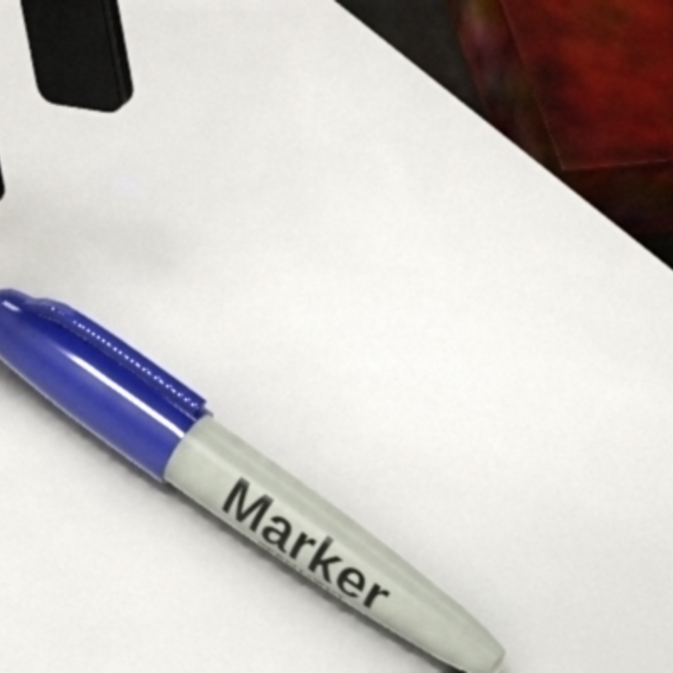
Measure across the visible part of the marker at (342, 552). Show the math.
Physical size ~ 1.5 cm
Edges: (320, 585), (361, 526)
Size in pixels = sqrt((361 - 320)**2 + (585 - 526)**2) = 72 px
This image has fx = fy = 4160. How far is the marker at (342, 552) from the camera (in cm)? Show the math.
Distance = focal length * physical size / size in pixels = 4160 * 1.5 / 72 = 86.7 cm
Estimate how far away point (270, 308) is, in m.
0.922
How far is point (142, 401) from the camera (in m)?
0.866
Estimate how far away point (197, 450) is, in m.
0.862
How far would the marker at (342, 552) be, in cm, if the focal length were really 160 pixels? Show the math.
Distance = focal length * physical size / size in pixels = 160 * 1.5 / 72 = 3.3 cm
